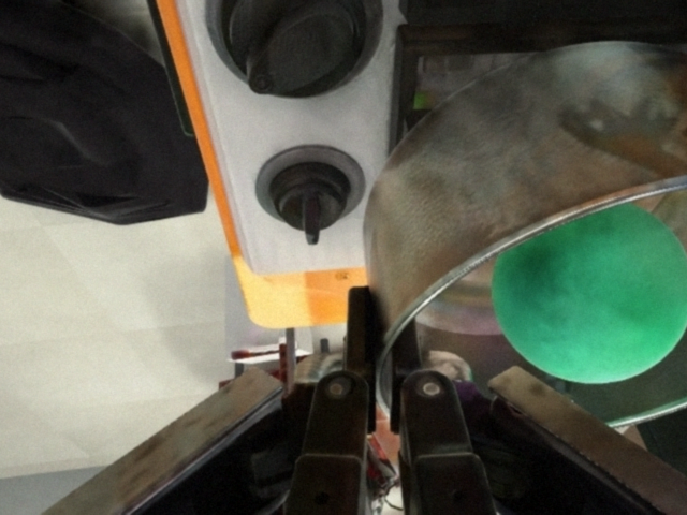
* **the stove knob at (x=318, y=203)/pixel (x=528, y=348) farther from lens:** The stove knob at (x=318, y=203).
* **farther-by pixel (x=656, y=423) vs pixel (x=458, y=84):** 53 millimetres.
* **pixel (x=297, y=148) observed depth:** 233 millimetres.
